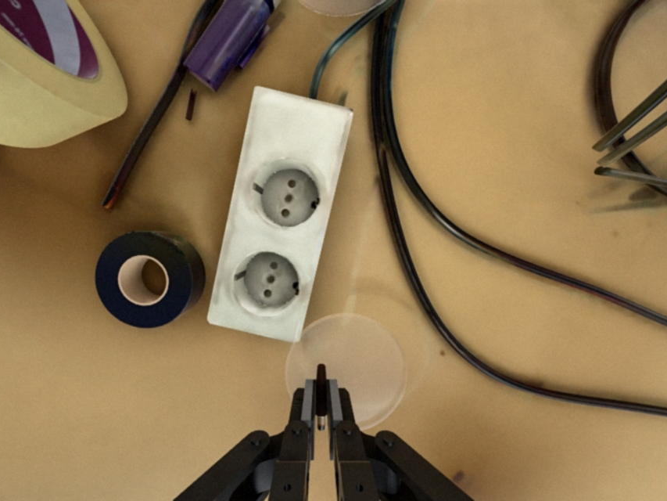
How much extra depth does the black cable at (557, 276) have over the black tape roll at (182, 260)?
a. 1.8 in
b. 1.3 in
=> b
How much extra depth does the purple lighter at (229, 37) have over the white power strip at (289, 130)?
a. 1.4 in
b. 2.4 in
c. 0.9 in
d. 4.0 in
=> c
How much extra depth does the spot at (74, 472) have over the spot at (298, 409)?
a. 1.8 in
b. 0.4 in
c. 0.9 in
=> a
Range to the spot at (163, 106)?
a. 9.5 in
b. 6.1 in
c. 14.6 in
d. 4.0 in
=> b
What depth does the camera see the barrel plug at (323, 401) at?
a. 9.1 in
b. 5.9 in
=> b
